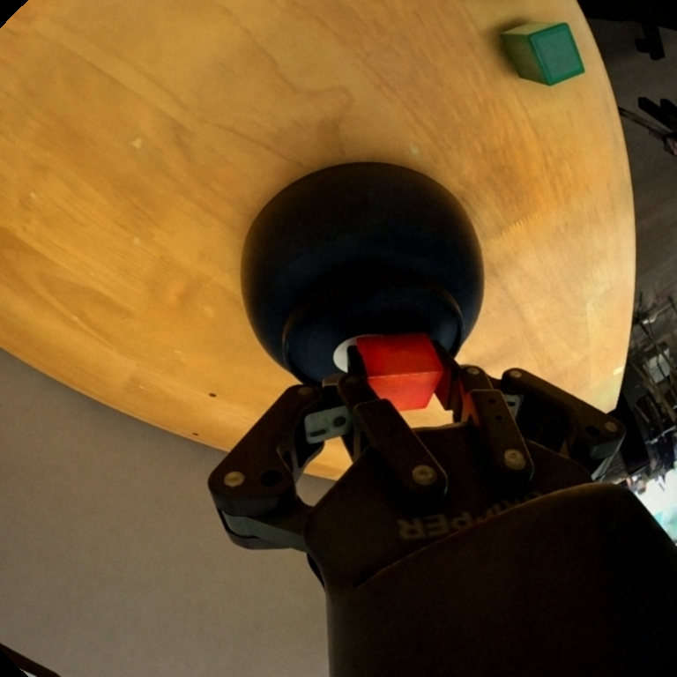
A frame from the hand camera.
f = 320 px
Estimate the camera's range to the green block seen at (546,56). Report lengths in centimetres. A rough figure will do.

8

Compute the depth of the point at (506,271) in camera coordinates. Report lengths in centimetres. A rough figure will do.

22

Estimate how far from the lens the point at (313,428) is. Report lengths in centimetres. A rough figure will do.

11

